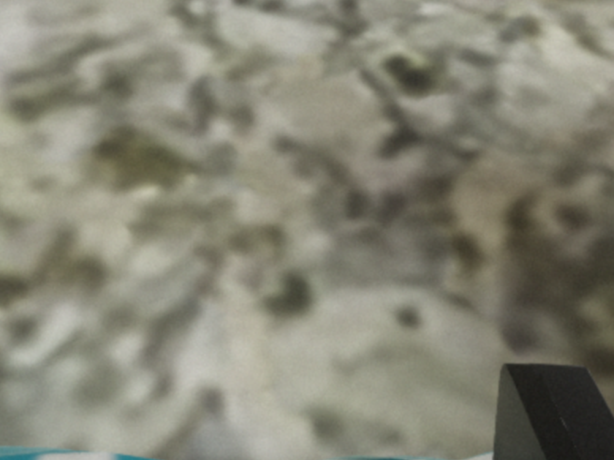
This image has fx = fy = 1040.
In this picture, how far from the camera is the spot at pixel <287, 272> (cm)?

16.0 centimeters.

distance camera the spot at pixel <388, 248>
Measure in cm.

16.4 centimeters.

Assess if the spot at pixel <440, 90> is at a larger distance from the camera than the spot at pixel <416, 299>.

Yes.

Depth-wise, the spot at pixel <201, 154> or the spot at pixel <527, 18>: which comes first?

The spot at pixel <201, 154>.

